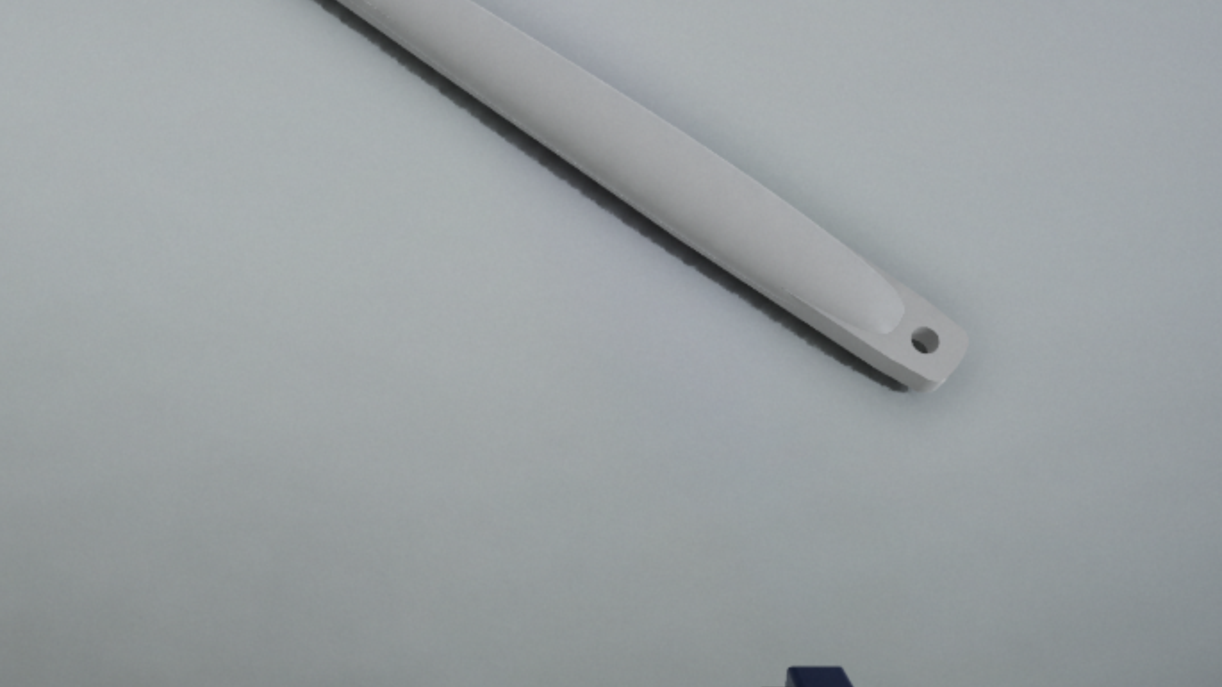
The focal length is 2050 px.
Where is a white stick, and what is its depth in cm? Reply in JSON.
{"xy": [767, 257], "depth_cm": 26.9}
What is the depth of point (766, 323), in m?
0.276
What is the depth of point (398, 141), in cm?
27.9
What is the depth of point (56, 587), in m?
0.254
